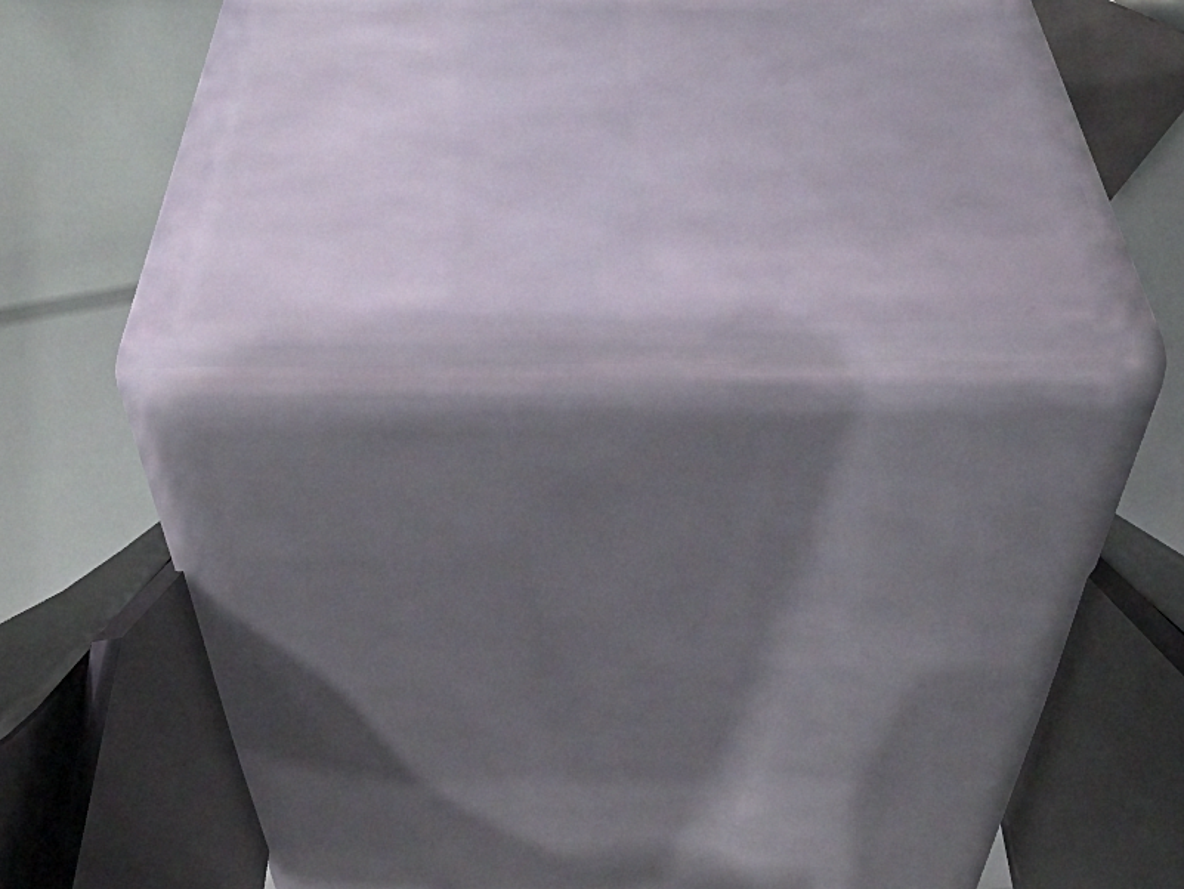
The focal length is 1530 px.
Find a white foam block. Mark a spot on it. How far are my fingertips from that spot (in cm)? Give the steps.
Where the fingertips would meet: at (622, 449), depth ≈ 14.6 cm
White foam block: at (630, 552), depth ≈ 10.8 cm
Ahead = object depth − fingertip depth = 10.8 − 14.6 = -3.8 cm
Right of the fingertips ≈ -0.1 cm
Down from the fingertips ≈ 1.0 cm
Straight-line distance = √(ahead² + right² + down²) = √((-3.8)² + (-0.1)² + 1.0²) = 3.9 cm
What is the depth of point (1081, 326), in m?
0.097
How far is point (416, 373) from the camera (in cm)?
9.7
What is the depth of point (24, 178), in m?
0.516
